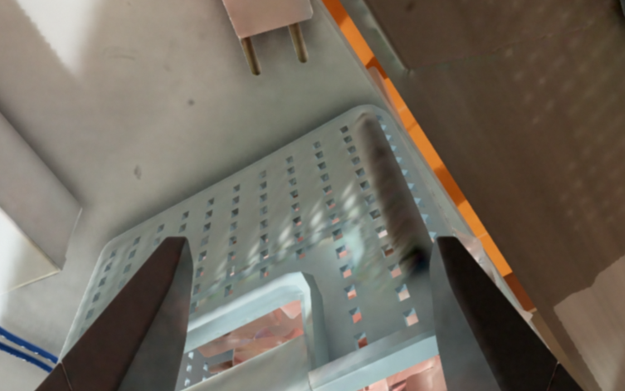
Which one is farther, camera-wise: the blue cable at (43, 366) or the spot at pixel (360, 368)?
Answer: I think the blue cable at (43, 366).
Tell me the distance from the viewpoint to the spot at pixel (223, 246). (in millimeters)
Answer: The camera is 225 mm from the spot at pixel (223, 246).
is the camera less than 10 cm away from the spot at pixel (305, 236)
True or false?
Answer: false
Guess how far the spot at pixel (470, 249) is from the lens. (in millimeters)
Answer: Estimated at 269 mm.
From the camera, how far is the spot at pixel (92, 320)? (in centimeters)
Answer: Somewhere near 23.4 cm.
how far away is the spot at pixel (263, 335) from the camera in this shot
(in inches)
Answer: It's 11.8 in away.
